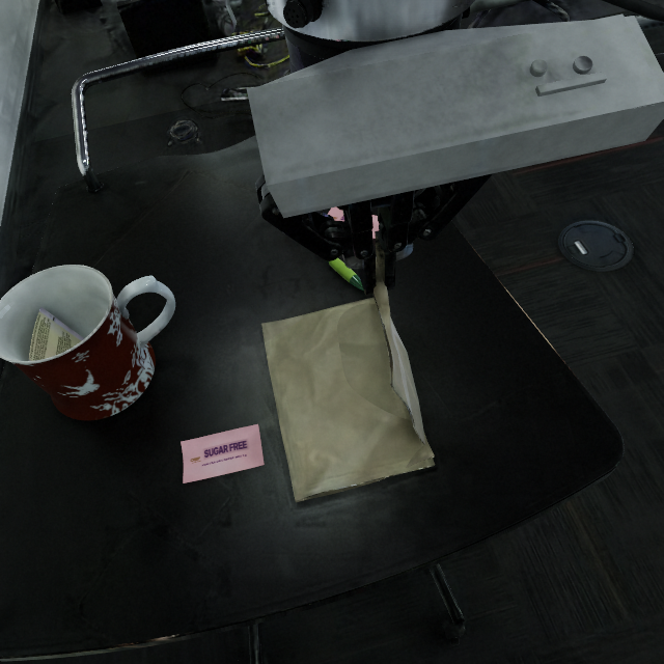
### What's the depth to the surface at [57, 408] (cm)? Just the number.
45.8

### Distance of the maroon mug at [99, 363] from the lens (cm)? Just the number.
40.9

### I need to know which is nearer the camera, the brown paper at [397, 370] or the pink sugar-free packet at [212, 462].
brown paper

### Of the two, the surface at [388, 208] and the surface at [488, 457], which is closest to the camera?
surface at [388, 208]

